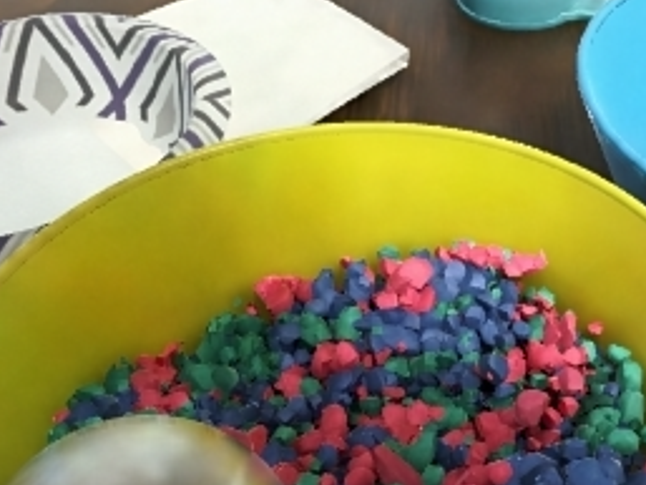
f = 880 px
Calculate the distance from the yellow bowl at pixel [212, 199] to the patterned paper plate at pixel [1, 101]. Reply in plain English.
The actual distance between the yellow bowl at pixel [212, 199] and the patterned paper plate at pixel [1, 101] is close to 18.2 cm.
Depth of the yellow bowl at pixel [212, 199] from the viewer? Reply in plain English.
The range from the camera to the yellow bowl at pixel [212, 199] is 25.4 cm.
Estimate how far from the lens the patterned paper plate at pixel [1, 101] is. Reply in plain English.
By my estimate, the patterned paper plate at pixel [1, 101] is 39.7 cm from the camera.
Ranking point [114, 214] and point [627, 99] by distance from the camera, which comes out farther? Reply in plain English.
Seen from the camera, of point [114, 214] and point [627, 99] the further one is point [627, 99].
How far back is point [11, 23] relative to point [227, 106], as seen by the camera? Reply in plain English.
The depth offset of point [11, 23] relative to point [227, 106] is 5.8 cm.
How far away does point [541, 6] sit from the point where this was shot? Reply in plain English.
Relative to the camera, point [541, 6] sits at a depth of 41.4 cm.
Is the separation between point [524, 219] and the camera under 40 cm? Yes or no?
yes
